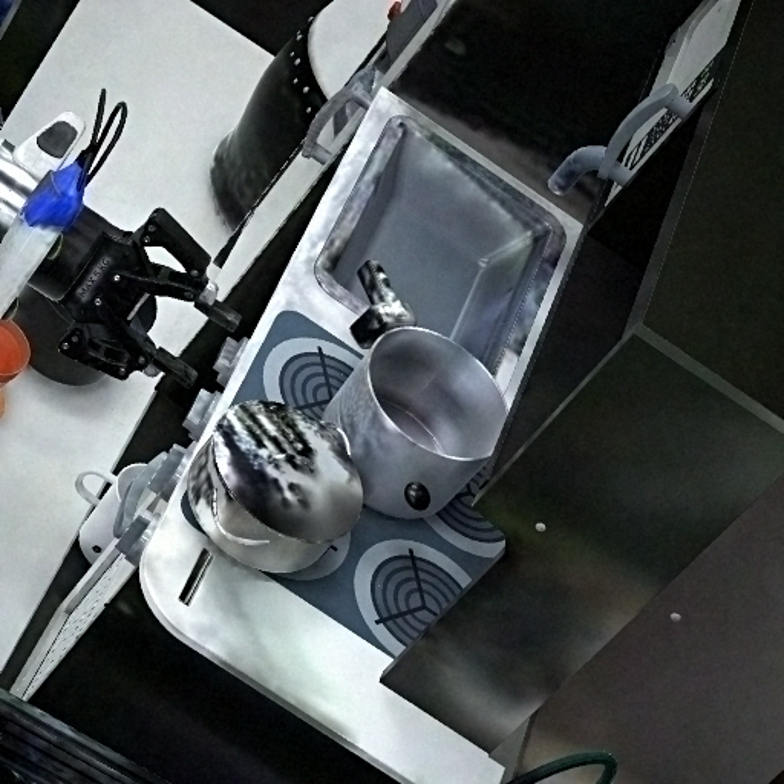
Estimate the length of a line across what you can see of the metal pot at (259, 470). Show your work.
Physical size ≈ 12.1 cm
Edge pixels: (227, 410), (348, 531)
Size in pixels = √((348 − 227)² + (531 − 410)²) = 171 px
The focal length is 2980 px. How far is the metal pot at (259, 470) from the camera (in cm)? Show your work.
Distance from the camera = focal length × physical size ÷ size in pixels = 2980 × 12.1 ÷ 171 = 210.9 cm
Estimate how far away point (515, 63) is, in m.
2.471
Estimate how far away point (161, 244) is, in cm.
225.8
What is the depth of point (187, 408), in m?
2.810
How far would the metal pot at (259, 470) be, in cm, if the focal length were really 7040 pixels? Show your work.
Distance from the camera = focal length × physical size ÷ size in pixels = 7040 × 12.1 ÷ 171 = 498.2 cm
